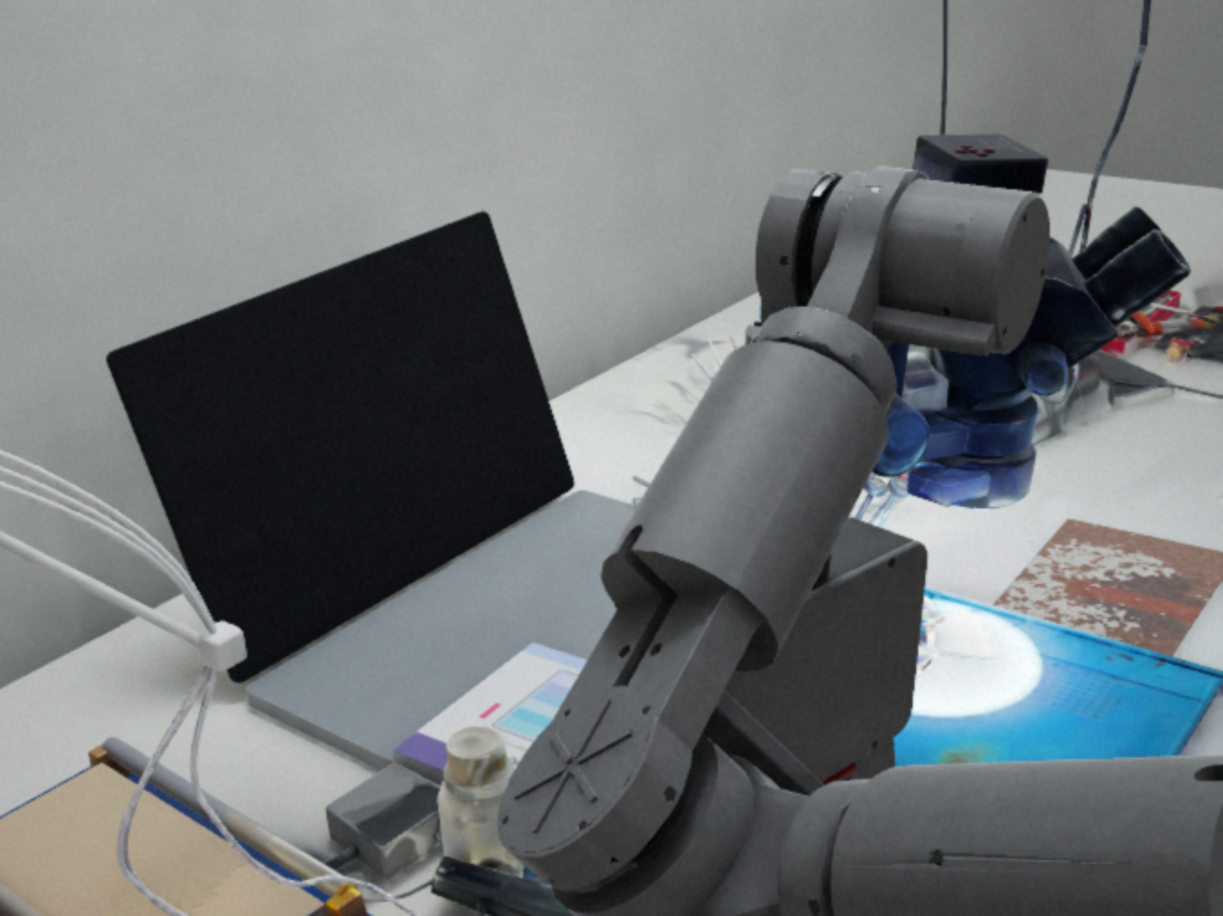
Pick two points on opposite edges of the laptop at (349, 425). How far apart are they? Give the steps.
Physical span ~ 28.7 cm
Endpoints: (295, 281), (409, 584)
Apparent span = sqrt((409 - 295)**2 + (584 - 281)**2) = 324 px
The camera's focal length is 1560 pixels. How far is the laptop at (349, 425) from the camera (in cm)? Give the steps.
Depth = focal length * physical span / apparent span = 1560 * 28.7 / 324 = 138.2 cm
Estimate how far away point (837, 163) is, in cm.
224.8
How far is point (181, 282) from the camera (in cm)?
140.9
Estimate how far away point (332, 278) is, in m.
1.362
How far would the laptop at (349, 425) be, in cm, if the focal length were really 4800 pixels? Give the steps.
Depth = focal length * physical span / apparent span = 4800 * 28.7 / 324 = 425.2 cm
